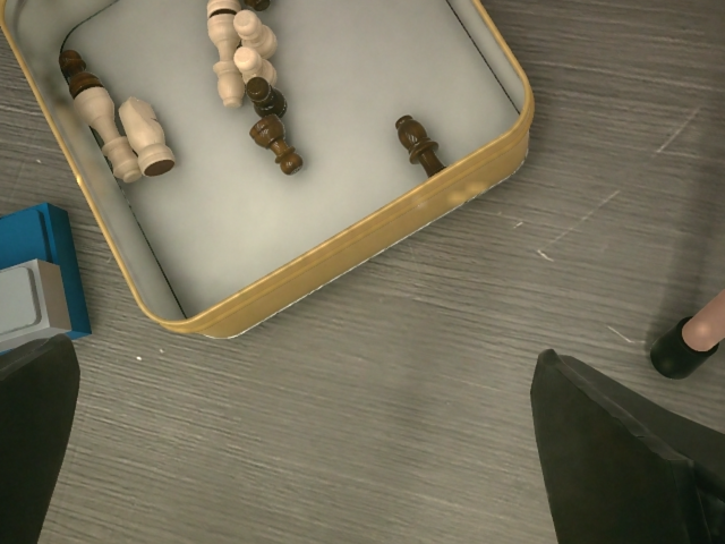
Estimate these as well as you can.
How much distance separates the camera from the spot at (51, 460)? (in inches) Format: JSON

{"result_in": 5.5}

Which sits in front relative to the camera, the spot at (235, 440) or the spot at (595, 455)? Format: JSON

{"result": "spot at (595, 455)"}

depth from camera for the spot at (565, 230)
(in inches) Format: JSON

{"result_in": 14.6}

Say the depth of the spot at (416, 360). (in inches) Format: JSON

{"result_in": 14.7}

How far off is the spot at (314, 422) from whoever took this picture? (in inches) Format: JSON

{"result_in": 14.8}

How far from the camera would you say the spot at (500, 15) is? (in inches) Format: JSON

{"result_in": 15.4}

